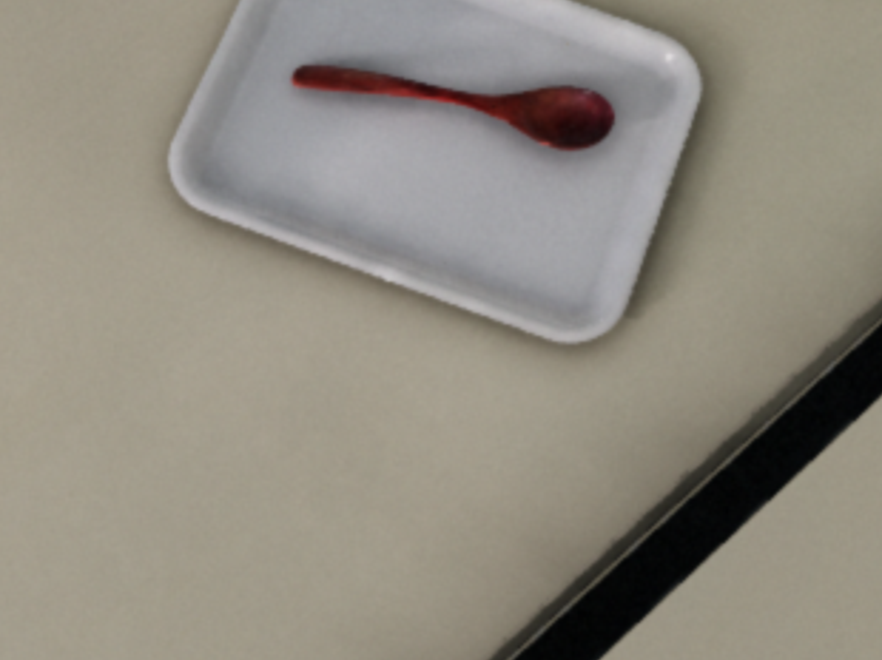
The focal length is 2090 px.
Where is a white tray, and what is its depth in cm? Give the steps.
Pixel: (462, 234)
Edge pixels: (219, 45), (662, 207)
Size in pixels = √((662 - 219)² + (207 - 45)²) = 472 px
True size ≈ 26.0 cm
Depth = focal length × true size / size in pixels = 2090 × 26.0 / 472 = 115.1 cm
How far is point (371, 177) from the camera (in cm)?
114.3
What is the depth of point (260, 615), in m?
1.035
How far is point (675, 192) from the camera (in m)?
1.168
